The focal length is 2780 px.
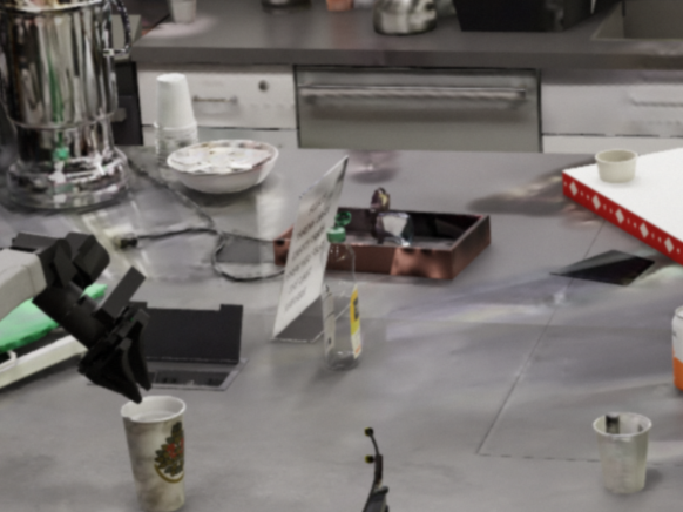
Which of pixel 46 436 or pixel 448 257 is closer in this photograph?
pixel 46 436

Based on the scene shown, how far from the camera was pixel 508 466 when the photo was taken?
3.962 meters

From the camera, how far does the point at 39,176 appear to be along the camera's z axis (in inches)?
204.61

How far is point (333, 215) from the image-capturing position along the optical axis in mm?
4591

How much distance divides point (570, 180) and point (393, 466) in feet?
3.929

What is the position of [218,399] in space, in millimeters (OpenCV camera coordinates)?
(-188, 221, 4266)

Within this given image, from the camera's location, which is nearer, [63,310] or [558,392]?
[63,310]

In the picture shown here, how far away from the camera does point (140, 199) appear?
5.224 m

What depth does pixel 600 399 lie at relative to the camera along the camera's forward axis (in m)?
4.171

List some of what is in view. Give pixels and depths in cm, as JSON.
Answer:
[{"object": "white cup", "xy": [622, 456], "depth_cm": 382.4}, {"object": "coffee urn", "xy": [53, 85], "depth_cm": 512.7}, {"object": "clear plastic bottle", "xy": [350, 354], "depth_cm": 434.4}, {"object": "white bowl", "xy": [251, 175], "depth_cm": 518.3}]

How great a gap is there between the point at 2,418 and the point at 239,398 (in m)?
0.363

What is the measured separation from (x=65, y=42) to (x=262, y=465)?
52.91 inches

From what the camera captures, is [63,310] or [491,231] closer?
[63,310]

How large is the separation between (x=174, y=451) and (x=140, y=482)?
0.068 m

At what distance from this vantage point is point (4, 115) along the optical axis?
17.798ft

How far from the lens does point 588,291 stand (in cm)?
460.7

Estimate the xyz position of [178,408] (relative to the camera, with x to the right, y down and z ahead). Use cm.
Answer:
(-22.7, 21.2, 388.7)

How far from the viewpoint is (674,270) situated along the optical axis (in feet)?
15.343
